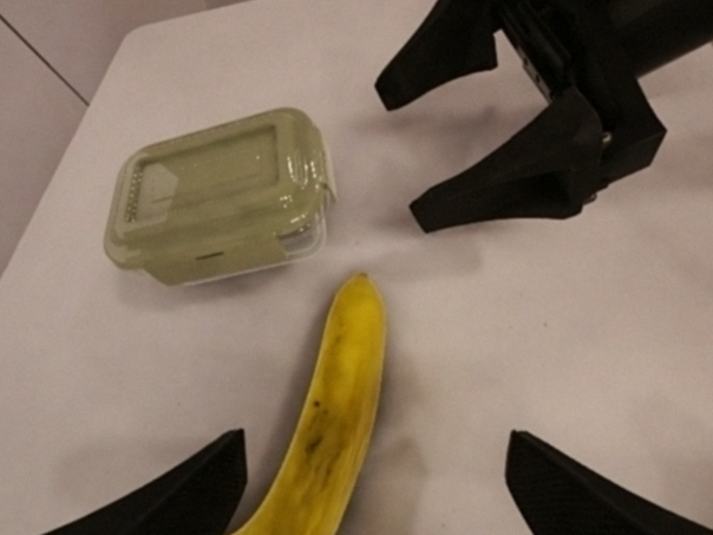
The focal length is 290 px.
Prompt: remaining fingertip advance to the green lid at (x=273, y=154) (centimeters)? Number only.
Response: 8.7

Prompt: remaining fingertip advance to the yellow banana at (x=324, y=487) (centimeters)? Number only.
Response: 0.8

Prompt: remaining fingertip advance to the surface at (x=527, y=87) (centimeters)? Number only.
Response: 17.1

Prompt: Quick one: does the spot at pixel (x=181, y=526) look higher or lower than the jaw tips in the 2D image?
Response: lower

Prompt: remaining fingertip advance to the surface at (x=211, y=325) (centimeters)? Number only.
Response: 9.8

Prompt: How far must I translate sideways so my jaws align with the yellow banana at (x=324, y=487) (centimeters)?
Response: left by 2.1

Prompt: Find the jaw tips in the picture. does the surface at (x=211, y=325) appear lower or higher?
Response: higher

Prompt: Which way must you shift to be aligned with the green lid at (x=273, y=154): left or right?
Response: left

